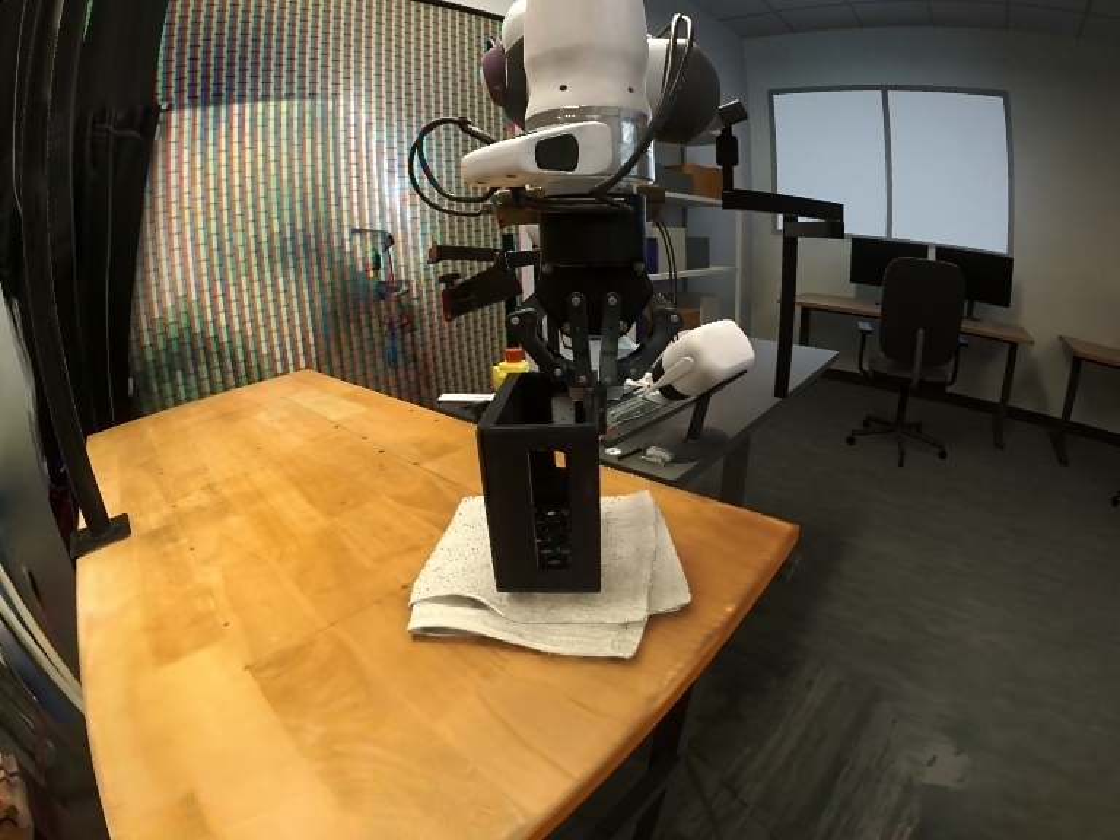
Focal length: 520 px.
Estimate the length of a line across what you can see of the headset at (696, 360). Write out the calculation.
True size ≈ 18.2 cm
Edges: (648, 387), (745, 335)
Size in the image = √((745 − 648)² + (387 − 335)²) = 110 px
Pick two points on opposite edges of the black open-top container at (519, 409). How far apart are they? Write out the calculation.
True size ≈ 7.9 cm
Edges: (481, 484), (600, 481)
Size in the image = √((600 − 481)² + (484 − 481)²) = 119 px
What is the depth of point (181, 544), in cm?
46.0
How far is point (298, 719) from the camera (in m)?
0.271
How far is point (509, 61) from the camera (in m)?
0.325
